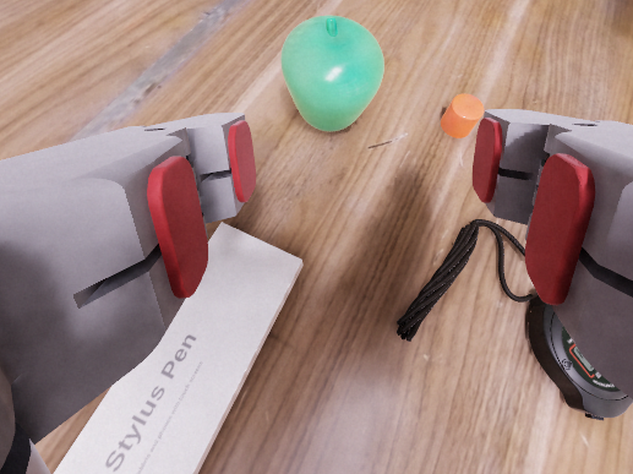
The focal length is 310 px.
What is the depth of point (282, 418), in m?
0.172
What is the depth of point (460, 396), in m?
0.185
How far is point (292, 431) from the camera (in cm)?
17.0
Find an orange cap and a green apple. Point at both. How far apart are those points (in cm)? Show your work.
Orange cap: at (465, 113), depth ≈ 24.4 cm
Green apple: at (323, 96), depth ≈ 19.5 cm
Offset across the image ≈ 10.8 cm
Depth offset = 24.4 − 19.5 = 4.9 cm
Distance = √(offset across the image² + depth offset²) = √(10.8² + 4.9²) = 11.9 cm
